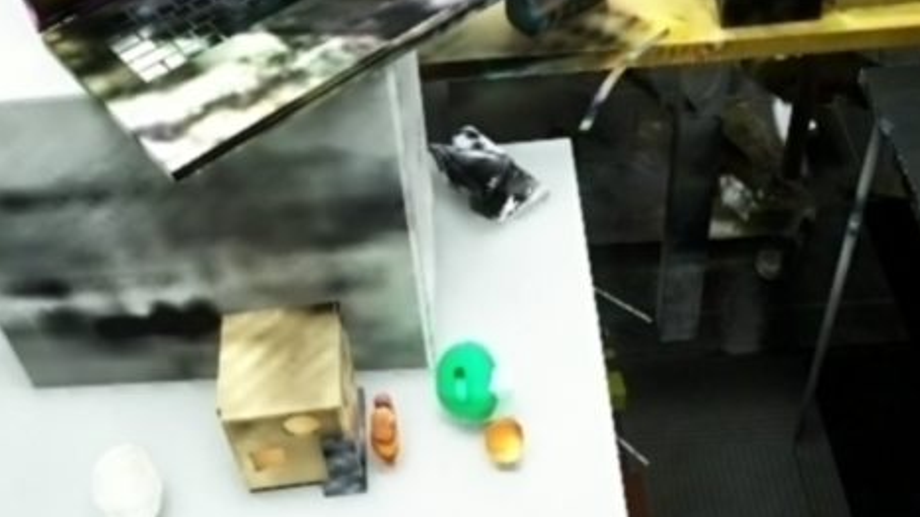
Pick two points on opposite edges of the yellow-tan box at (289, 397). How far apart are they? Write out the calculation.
Actual size ≈ 18.6 cm
Edges: (278, 309), (301, 486)
Apparent size = √((301 − 278)² + (486 − 309)²) = 178 px
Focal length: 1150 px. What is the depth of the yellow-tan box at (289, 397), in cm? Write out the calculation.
Depth = focal length × actual size ÷ apparent size = 1150 × 18.6 ÷ 178 = 120.2 cm
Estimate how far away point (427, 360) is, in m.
1.26
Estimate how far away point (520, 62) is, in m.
1.41
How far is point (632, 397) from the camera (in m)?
1.97
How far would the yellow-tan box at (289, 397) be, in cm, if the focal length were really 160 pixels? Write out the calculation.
Depth = focal length × actual size ÷ apparent size = 160 × 18.6 ÷ 178 = 16.7 cm
